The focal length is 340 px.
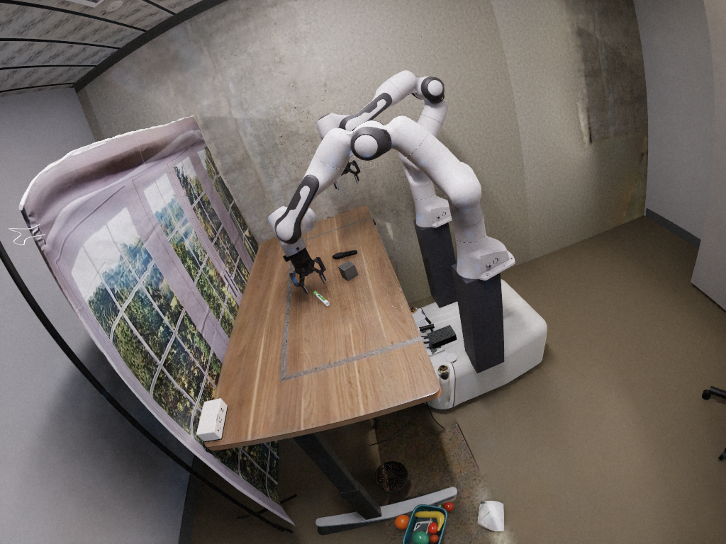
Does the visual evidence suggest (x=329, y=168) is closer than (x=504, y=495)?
Yes

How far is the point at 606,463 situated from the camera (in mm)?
1070

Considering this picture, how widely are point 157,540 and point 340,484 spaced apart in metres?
1.11

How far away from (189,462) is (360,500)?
1200 millimetres

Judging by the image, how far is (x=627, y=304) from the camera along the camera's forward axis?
174.4cm

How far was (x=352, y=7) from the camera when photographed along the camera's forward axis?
1458 mm

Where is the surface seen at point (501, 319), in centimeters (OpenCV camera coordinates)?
(55.8, 19.0, 126.6)

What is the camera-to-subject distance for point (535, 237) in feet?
7.79

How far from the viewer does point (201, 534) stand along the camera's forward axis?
1304 millimetres

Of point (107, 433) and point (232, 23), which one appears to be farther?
point (232, 23)

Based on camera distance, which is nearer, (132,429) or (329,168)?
(329,168)

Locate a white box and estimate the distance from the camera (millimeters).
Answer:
(215, 431), 842 millimeters

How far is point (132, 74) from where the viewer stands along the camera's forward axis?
1429 millimetres

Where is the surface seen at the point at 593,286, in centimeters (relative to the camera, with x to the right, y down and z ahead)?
(163.7, 10.3, 199.6)

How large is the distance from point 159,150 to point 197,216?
13.85 inches

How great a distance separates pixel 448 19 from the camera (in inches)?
60.43

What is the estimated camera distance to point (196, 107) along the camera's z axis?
1.62m

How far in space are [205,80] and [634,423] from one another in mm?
2912
